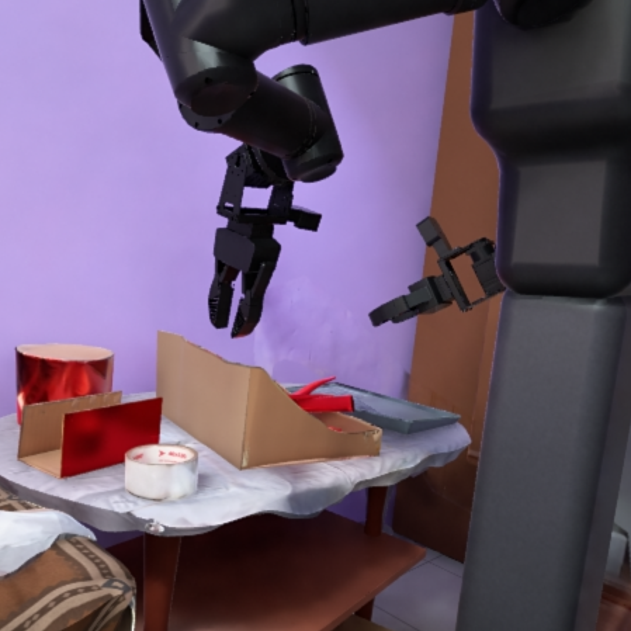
How far into the scene is the crumpled white cloth at 11,550, counting from the camera?
Answer:
roughly 23.6 inches
From the camera's point of view, how much farther is the surface at 25,183 than the large cardboard box at 215,388?
Answer:
roughly 6.0 inches
Give me the range from the camera to the wide tape roll at 148,472.
Answer:
roughly 29.3 inches
How much further from the camera does the surface at 131,342 appear to be than the surface at 544,592?
Answer:
roughly 20.5 inches
Compute the depth of the surface at 361,180 in camera coordinates.
Answer:
roughly 65.2 inches
Can you tell me whether the surface at 0,550 or the surface at 99,52 is closer to the camera?
Answer:
the surface at 0,550
So how far is the crumpled white cloth at 11,550 from the surface at 99,52?
Answer:
roughly 33.6 inches
